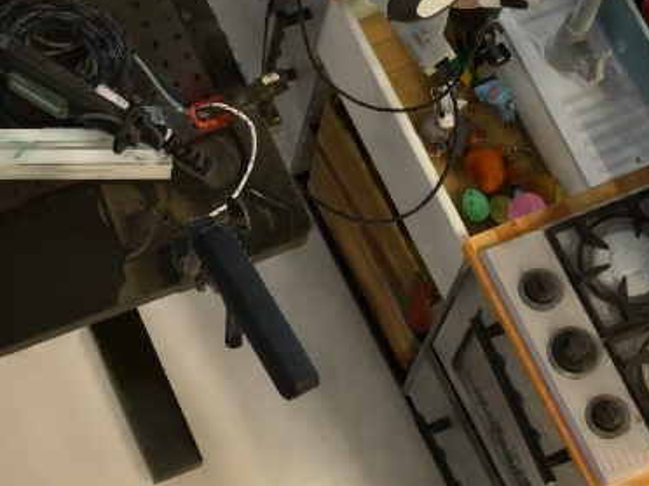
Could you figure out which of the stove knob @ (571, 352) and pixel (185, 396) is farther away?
The farther one is pixel (185, 396).
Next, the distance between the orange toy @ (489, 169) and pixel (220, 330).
0.60 meters
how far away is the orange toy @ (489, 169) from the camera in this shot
I'd say 2.87 meters.
